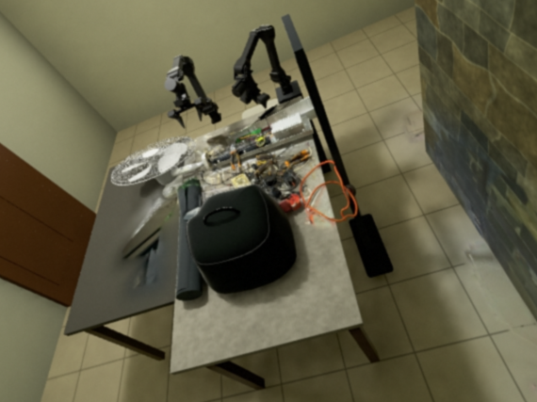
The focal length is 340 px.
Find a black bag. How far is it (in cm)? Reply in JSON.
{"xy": [234, 258], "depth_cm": 117.8}
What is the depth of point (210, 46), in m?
3.394
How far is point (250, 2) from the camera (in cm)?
314.2
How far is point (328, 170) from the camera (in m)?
2.437
